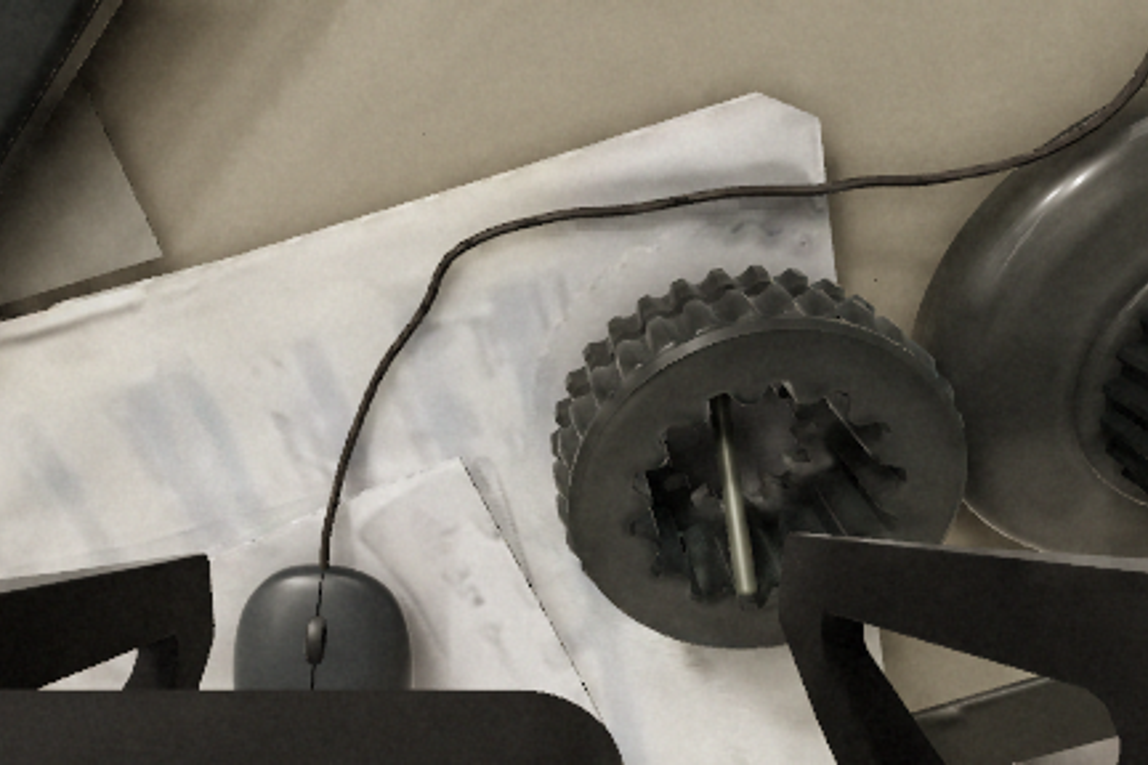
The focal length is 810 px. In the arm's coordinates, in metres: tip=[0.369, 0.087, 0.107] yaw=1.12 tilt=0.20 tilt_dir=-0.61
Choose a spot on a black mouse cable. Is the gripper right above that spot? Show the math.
Black mouse cable: pixel (455, 251)
Where the gripper would land: (498, 335)
Offset right in the image ~ -0.011 m
Offset up in the image ~ 0.023 m
Image right, in the arm's axes = (cos(yaw), sin(yaw)) = (cos(1.12), sin(1.12)) = (0.436, 0.900)
Image up, in the arm's axes = (-sin(yaw), cos(yaw)) = (-0.900, 0.436)
Move = offset right * image right + offset up * image up = -0.011 * (0.436, 0.900) + 0.023 * (-0.900, 0.436) = (-0.025, 0.000) m
New position = tip + move = (0.369, 0.087) + (-0.025, 0.000) = (0.344, 0.087) m
Distance to move = sqrt((-0.025)**2 + 0.000**2) = 0.025 m
Lined up (within 0.02 m)? 0.025 >= 0.02, so no
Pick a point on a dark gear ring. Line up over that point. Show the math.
Dark gear ring: pixel (668, 365)
Where the gripper would land: (498, 335)
Offset right in the image ~ 0.037 m
Offset up in the image ~ 0.008 m (as if seen from straight overhead; perspective puts the point's pixel below the landing spot)
Image right, in the arm's axes = (cos(yaw), sin(yaw)) = (cos(1.12), sin(1.12)) = (0.436, 0.900)
Image up, in the arm's axes = (-sin(yaw), cos(yaw)) = (-0.900, 0.436)
Move = offset right * image right + offset up * image up = 0.037 * (0.436, 0.900) + 0.008 * (-0.900, 0.436) = (0.009, 0.037) m
New position = tip + move = (0.369, 0.087) + (0.009, 0.037) = (0.378, 0.124) m
Distance to move = sqrt(0.009**2 + 0.037**2) = 0.038 m
Lined up before the move (within 0.02 m)? 0.038 >= 0.02, so no
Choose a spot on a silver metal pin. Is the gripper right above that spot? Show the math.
Silver metal pin: pixel (726, 434)
Where the gripper would land: (498, 335)
Offset right in the image ~ 0.059 m
Offset up in the image ~ -0.020 m
Image right, in the arm's axes = (cos(yaw), sin(yaw)) = (cos(1.12), sin(1.12)) = (0.436, 0.900)
Image up, in the arm's axes = (-sin(yaw), cos(yaw)) = (-0.900, 0.436)
Move = offset right * image right + offset up * image up = 0.059 * (0.436, 0.900) + (-0.020) * (-0.900, 0.436) = (0.044, 0.044) m
New position = tip + move = (0.369, 0.087) + (0.044, 0.044) = (0.413, 0.131) m
Distance to move = sqrt(0.044**2 + 0.044**2) = 0.062 m
Lined up (within 0.02 m)? 0.062 >= 0.02, so no
